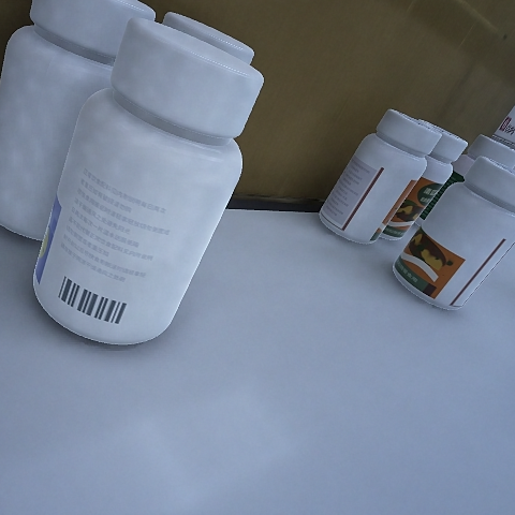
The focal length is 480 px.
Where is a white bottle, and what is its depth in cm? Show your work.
Pixel: (475, 221)
Endpoints: (422, 299), (493, 198)
Size in the image = √((493 − 422)² + (299 − 198)²) = 123 px
Physical size ≈ 6.7 cm
Distance from the camera = focal length × physical size ÷ size in the image = 480 × 6.7 ÷ 123 = 26.1 cm
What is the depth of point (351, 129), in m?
0.348
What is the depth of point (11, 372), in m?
0.129
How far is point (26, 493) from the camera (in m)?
0.104
